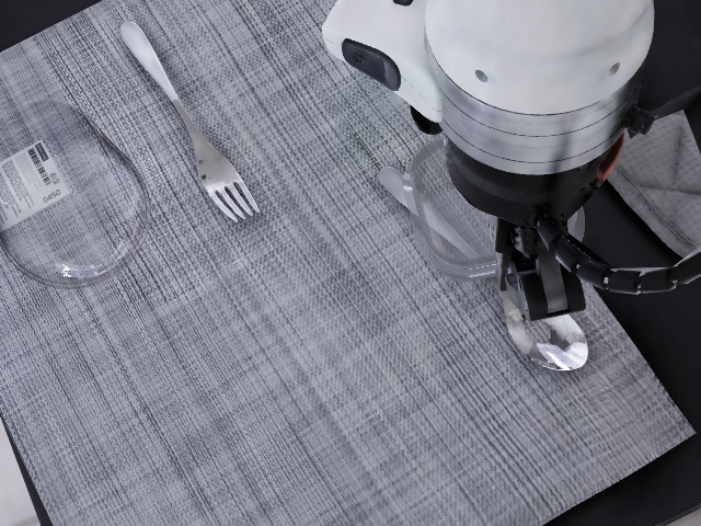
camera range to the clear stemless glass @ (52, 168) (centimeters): 85
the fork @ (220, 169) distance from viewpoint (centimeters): 87
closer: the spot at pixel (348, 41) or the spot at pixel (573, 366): spot at pixel (348, 41)
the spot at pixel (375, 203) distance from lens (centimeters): 85
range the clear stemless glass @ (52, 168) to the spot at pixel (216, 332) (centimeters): 14
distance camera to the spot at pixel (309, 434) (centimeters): 79
